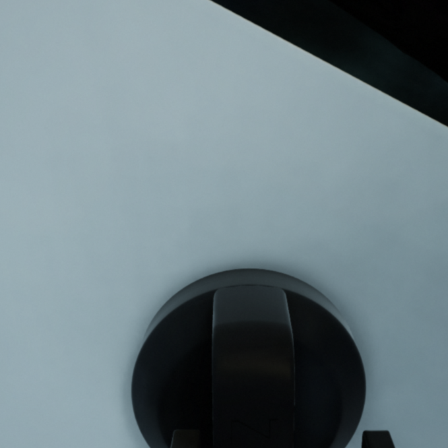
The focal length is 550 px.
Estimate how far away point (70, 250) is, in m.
0.177
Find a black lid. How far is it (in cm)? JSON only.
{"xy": [262, 363], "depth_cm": 13.4}
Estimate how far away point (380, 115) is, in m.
0.169
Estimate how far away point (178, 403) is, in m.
0.165
